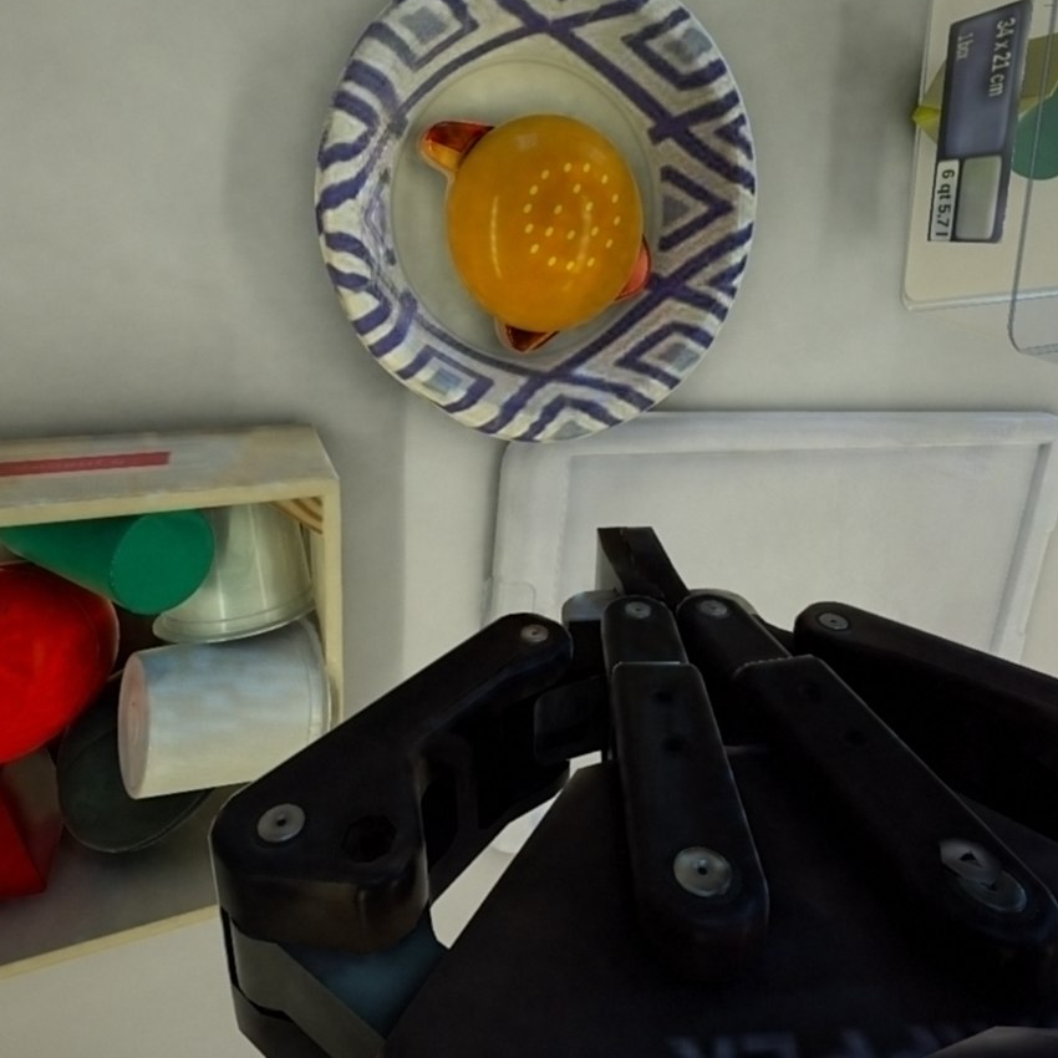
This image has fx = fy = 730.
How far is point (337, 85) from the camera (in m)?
0.199
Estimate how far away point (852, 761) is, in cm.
8.2
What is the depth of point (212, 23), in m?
0.213
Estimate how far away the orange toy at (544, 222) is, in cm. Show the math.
Actual size ≈ 7.0 cm
Edge pixels: (544, 113), (544, 332)
Apparent size = 332 - 113 = 219 px
Distance from the camera = focal length · actual size / apparent size = 730 · 7.0 / 219 = 23.3 cm
